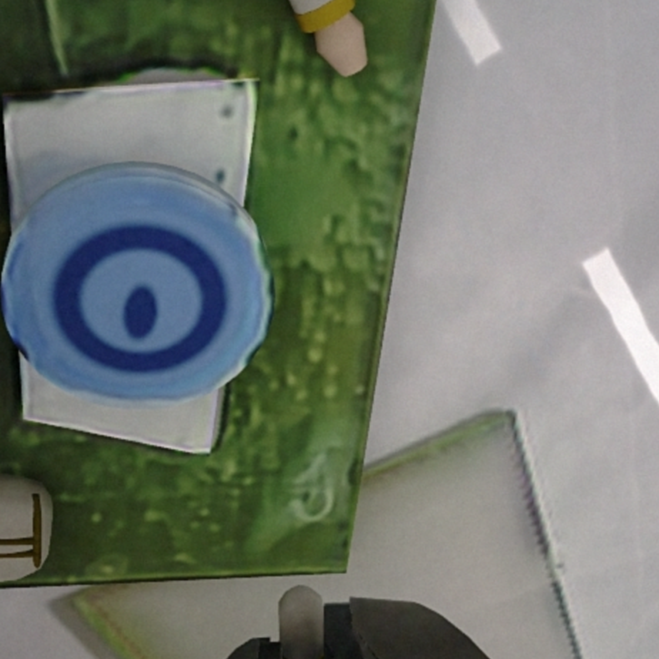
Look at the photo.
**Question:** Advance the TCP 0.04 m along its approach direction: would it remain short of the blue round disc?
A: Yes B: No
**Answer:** B

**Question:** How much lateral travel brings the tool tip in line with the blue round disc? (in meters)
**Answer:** 0.020 m to the left

